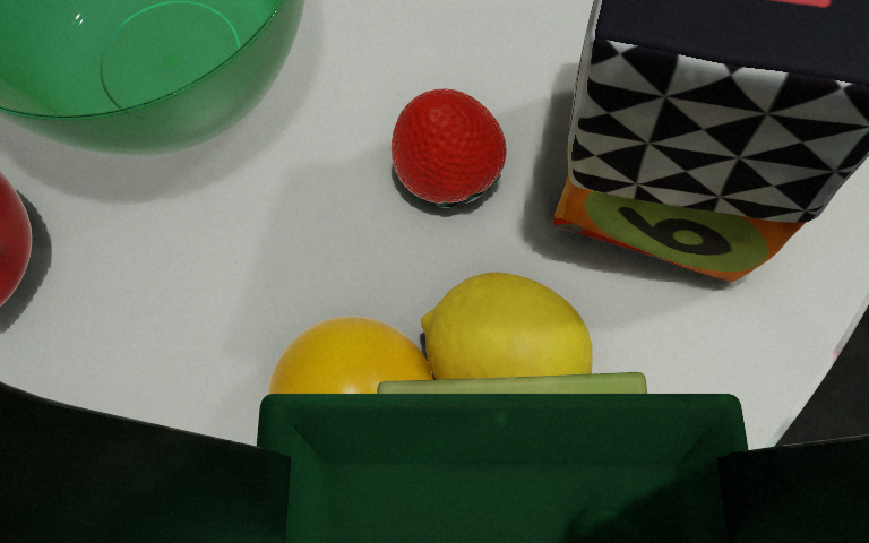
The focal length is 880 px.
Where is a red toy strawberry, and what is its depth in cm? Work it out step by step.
Position in the image: (466, 151)
Opposite edges: (411, 100), (481, 194)
Span in pixels = sqrt((481 - 411)**2 + (194 - 100)**2) = 117 px
Actual span ~ 4.7 cm
Distance from the camera = focal length * actual span / span in pixels = 880 * 4.7 / 117 = 35.4 cm
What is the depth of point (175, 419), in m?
0.34
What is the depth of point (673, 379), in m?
0.34
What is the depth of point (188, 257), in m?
0.36
